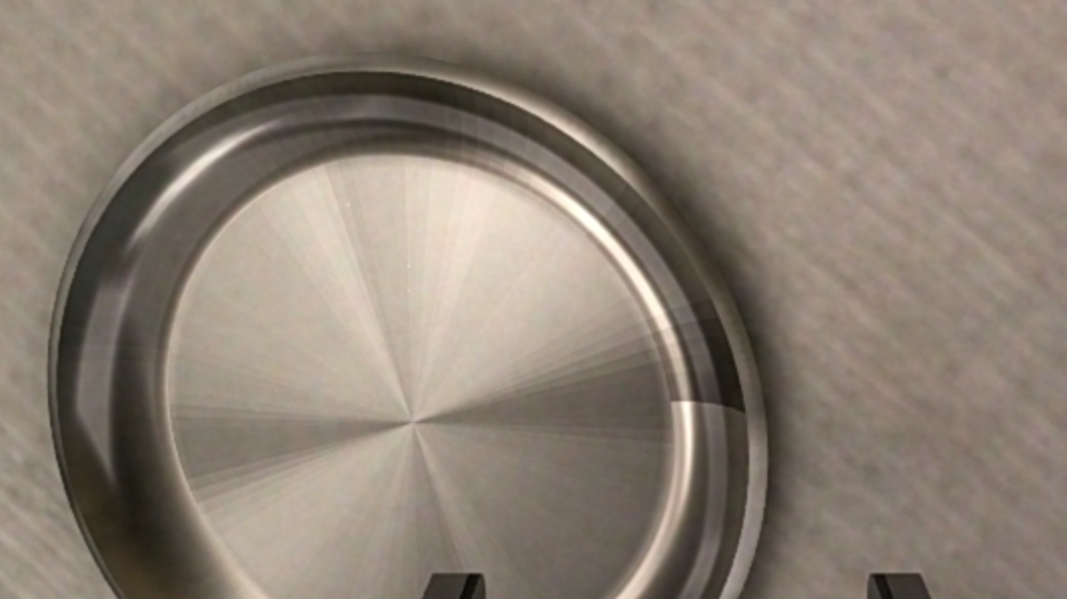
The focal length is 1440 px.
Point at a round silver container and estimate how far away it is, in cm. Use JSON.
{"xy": [292, 356], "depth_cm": 27.8}
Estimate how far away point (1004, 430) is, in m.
0.257
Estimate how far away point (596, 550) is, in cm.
27.6
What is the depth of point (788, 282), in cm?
25.8
